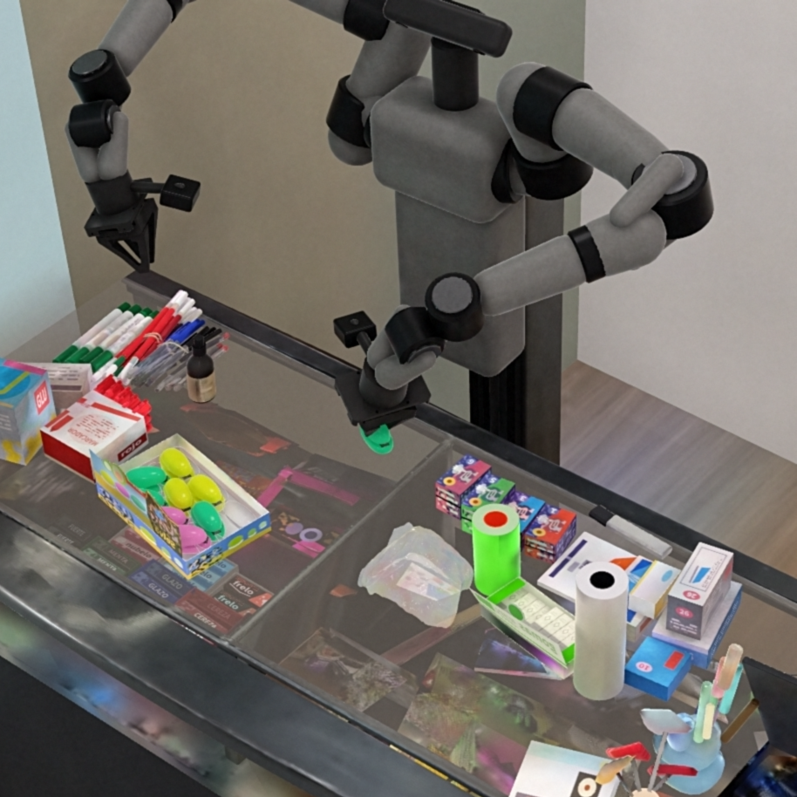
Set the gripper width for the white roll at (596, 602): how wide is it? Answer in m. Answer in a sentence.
To fit around the white roll at (596, 602), the fingers should spread 0.06 metres.
